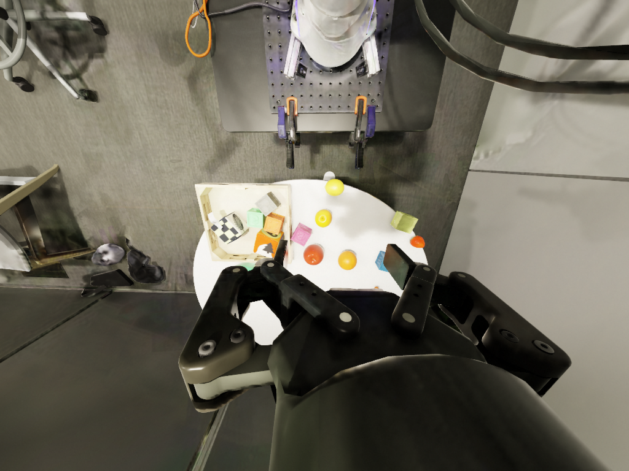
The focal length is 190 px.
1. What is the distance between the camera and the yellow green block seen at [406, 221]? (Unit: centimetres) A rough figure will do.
Roughly 60 centimetres
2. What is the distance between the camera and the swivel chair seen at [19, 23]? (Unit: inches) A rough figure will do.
Roughly 33 inches
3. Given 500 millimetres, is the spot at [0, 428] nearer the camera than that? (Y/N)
N
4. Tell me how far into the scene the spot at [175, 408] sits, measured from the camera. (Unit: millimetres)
Roughly 930 millimetres
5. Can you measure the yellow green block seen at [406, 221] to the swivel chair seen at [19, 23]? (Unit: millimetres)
Roughly 1901 millimetres
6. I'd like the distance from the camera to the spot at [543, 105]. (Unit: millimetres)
Roughly 821 millimetres
